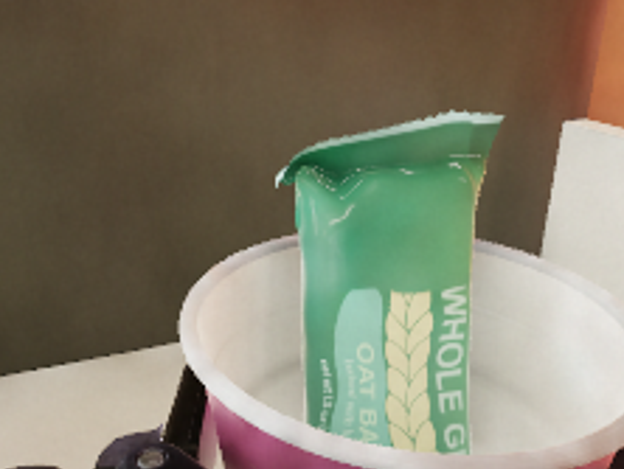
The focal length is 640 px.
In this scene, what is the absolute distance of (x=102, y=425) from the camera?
0.906 feet

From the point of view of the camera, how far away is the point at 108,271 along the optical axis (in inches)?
12.24

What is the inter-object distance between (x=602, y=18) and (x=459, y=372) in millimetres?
311

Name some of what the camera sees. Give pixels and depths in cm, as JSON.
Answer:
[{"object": "green snack bar", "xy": [400, 372], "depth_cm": 14.8}]

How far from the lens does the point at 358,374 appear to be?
147 millimetres

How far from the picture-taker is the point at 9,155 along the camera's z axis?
0.898 feet

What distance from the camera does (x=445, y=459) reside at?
9.3 centimetres

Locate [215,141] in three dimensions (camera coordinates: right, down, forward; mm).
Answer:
(-49, -45, 311)

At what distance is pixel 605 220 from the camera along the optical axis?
38.2 cm

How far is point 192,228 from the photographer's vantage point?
0.322m

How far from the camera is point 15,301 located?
29.7 centimetres

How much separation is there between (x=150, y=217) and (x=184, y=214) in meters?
0.017

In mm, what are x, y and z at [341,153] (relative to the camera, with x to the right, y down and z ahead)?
(6, -19, 150)
